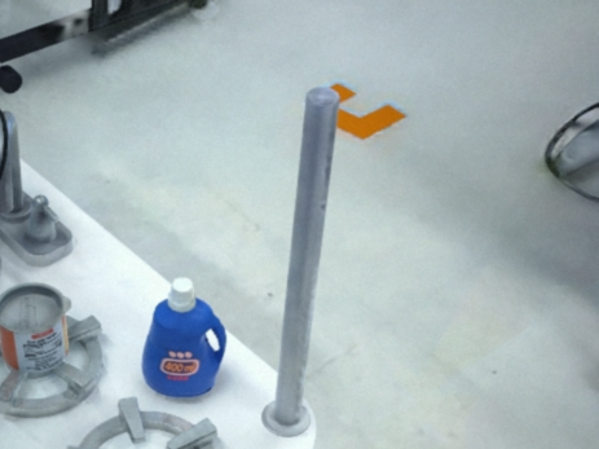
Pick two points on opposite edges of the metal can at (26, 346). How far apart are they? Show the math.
Real span: about 6.3 cm
Opposite edges: (1, 350), (68, 341)
Span in the image = sqrt((68 - 1)^2 + (350 - 341)^2) = 68 px
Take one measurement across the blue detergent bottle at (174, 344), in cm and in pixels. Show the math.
Real span: about 7.4 cm
Opposite edges: (146, 337), (222, 358)
Span in the image = sqrt((222 - 146)^2 + (358 - 337)^2) = 79 px
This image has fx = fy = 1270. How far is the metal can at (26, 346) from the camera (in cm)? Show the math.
Distance = focal length * real span / span in the image = 1270 * 6.3 / 68 = 117.7 cm
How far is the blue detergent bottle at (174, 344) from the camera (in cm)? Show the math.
Distance = focal length * real span / span in the image = 1270 * 7.4 / 79 = 119.0 cm
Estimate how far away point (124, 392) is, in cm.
119.8
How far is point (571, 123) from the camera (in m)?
2.318
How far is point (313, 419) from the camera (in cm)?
117.9
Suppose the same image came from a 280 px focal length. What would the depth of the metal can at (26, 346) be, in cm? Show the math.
Distance = focal length * real span / span in the image = 280 * 6.3 / 68 = 25.9 cm
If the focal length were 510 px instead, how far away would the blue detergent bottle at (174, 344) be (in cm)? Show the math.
Distance = focal length * real span / span in the image = 510 * 7.4 / 79 = 47.8 cm
